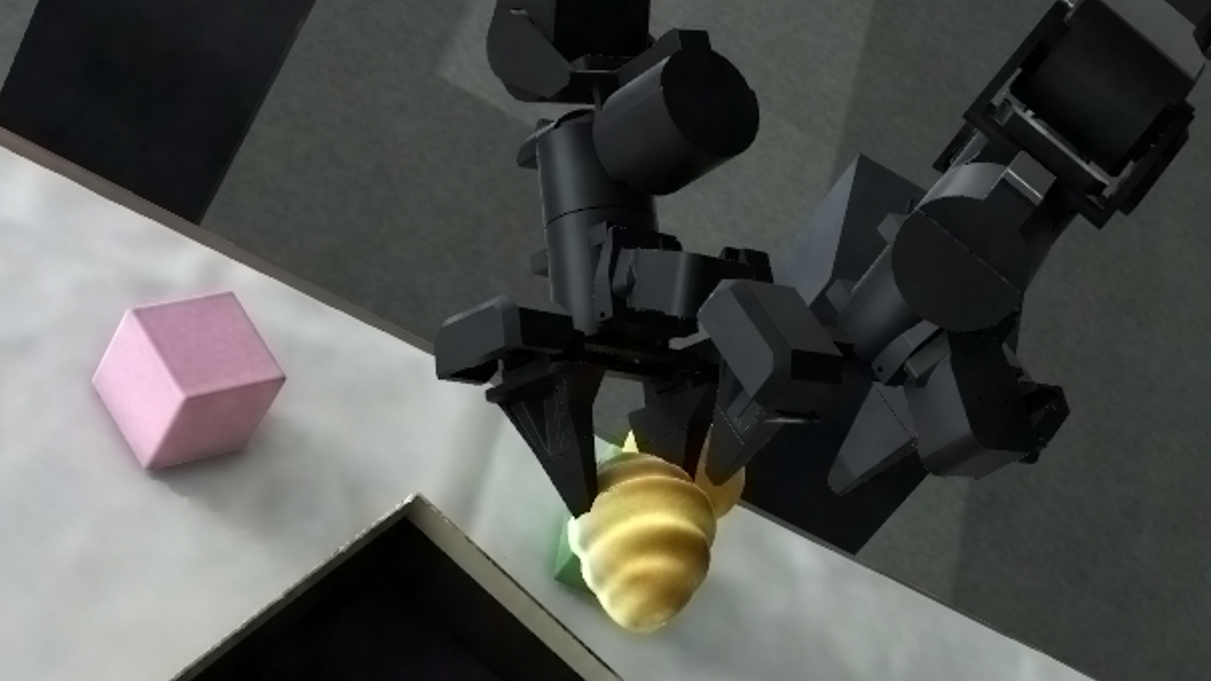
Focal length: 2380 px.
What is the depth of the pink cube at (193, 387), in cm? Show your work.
Real span ≈ 9.2 cm
Opposite edges: (144, 305), (231, 449)
Span in the image = √((231 - 144)² + (449 - 305)²) = 168 px
Distance from the camera = focal length · real span / span in the image = 2380 · 9.2 / 168 = 130.3 cm
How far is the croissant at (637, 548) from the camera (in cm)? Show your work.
Real span ≈ 7.9 cm
Opposite edges: (606, 611), (678, 467)
Span in the image = √((678 - 606)² + (611 - 467)²) = 161 px
Distance from the camera = focal length · real span / span in the image = 2380 · 7.9 / 161 = 116.8 cm
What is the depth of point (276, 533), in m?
1.253
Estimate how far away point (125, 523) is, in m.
1.206
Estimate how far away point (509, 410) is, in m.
1.158
